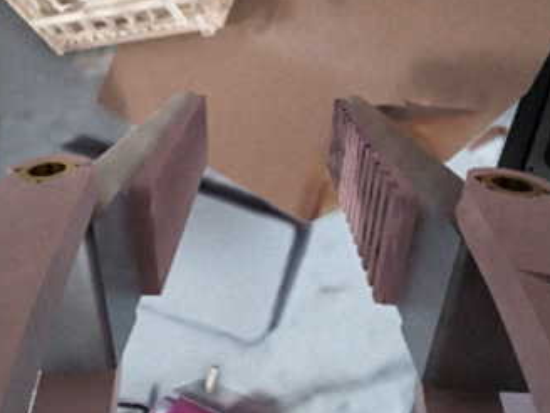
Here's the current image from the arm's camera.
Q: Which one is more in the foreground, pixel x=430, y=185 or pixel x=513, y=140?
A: pixel x=430, y=185
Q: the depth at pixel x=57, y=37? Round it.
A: approx. 23 cm
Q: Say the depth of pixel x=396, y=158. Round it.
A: approx. 7 cm
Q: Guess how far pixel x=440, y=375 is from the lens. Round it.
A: approx. 5 cm
